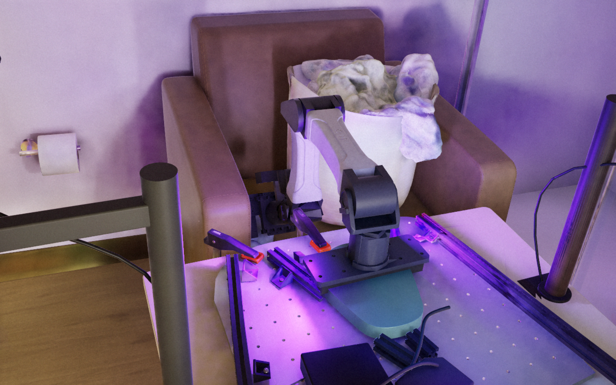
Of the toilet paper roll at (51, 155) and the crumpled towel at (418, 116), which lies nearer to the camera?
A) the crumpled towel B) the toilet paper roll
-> A
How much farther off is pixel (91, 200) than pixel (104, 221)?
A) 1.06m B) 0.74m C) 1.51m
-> C
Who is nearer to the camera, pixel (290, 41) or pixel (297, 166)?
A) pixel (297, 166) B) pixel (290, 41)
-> A
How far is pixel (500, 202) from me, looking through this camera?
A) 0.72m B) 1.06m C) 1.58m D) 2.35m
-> C
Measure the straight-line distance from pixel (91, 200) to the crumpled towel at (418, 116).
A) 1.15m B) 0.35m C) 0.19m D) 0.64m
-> A
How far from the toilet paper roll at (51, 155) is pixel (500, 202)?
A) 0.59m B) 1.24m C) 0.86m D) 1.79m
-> B
